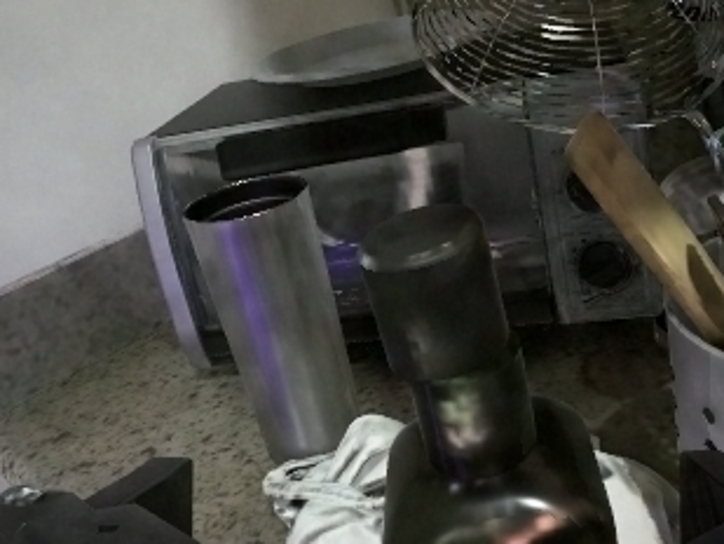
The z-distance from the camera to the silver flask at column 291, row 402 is 52.8 cm.
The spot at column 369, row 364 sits 65.9 cm from the camera.
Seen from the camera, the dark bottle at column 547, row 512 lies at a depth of 18.2 cm.
